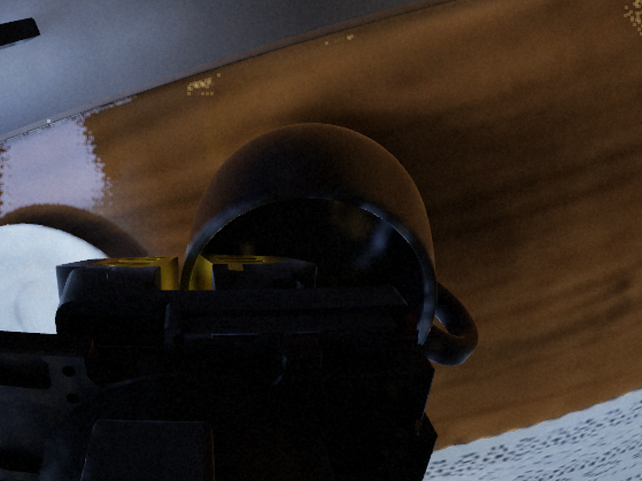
Identify whichever of pixel (x=253, y=473) and pixel (x=548, y=200) lies farther from the camera. Format: JSON
Answer:
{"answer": "pixel (x=548, y=200)"}
camera to pixel (x=294, y=282) distance pls
Answer in inches. Format: JSON
Answer:
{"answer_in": 4.8}
Give the depth of pixel (x=374, y=93) relative to the camera. Answer in inches. Format: JSON
Answer:
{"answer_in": 8.6}
